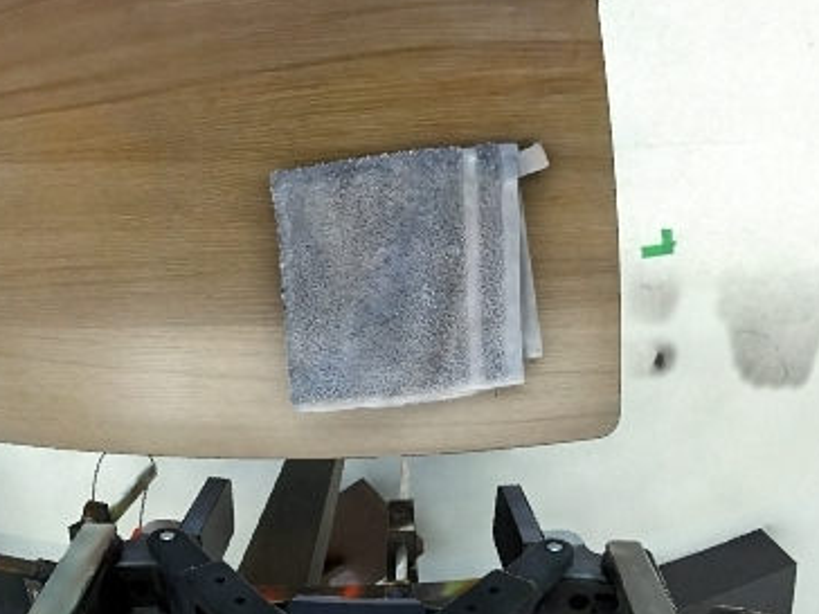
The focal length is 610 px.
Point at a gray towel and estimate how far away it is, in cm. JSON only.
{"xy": [442, 244], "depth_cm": 40.6}
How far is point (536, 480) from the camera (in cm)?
115.0
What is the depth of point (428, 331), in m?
0.41
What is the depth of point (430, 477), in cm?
115.8
